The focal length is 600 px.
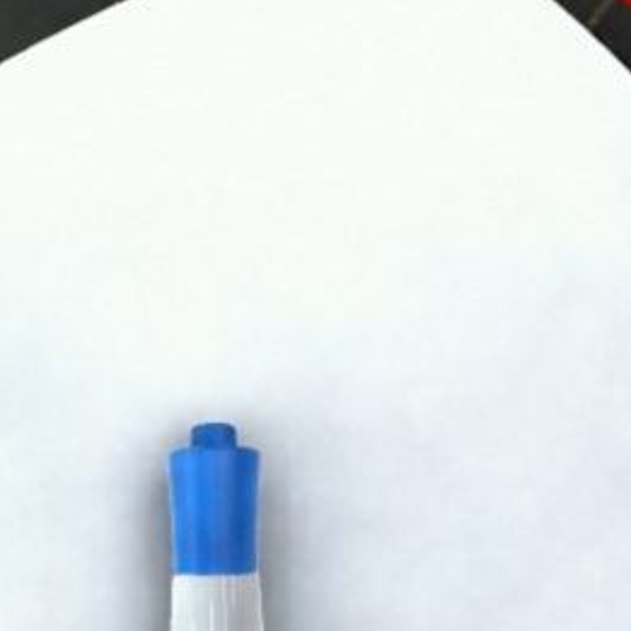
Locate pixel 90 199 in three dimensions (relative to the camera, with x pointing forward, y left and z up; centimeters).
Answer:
(13.6, 5.3, 2.8)

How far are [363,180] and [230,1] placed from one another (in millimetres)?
75

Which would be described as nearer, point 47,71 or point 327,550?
point 327,550

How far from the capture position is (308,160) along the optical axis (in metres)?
0.152

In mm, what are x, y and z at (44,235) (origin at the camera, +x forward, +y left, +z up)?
(130, 63, 19)

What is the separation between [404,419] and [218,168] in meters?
0.075

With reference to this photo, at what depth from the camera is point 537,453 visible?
0.136 m

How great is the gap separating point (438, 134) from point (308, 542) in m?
0.114

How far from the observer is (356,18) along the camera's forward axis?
0.177m

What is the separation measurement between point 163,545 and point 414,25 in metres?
0.169

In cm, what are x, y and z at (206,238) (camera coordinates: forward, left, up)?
(13.8, 2.5, 1.8)

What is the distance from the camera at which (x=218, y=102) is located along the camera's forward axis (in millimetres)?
154

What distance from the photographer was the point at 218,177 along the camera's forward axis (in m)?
0.145

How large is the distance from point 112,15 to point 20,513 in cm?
14.3

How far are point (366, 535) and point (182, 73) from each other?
127 mm

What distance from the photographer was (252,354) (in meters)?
0.131

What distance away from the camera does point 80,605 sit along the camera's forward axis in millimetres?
104

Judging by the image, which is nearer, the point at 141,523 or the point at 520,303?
the point at 141,523

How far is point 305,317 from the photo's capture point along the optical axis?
0.136 meters

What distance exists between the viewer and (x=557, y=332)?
149mm

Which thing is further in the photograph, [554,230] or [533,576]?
[554,230]
